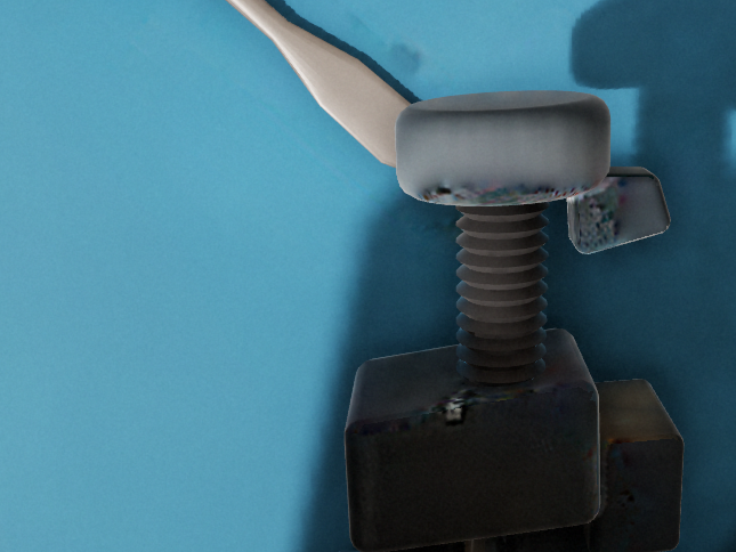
More than 60 millimeters between the camera and the point at (548,509)?

Yes

how far away is the point at (482,41) from the camera in this shot
Answer in mm.

115 millimeters

What's nearer the camera in this picture, the point at (536,510) or the point at (83,175)?

The point at (536,510)

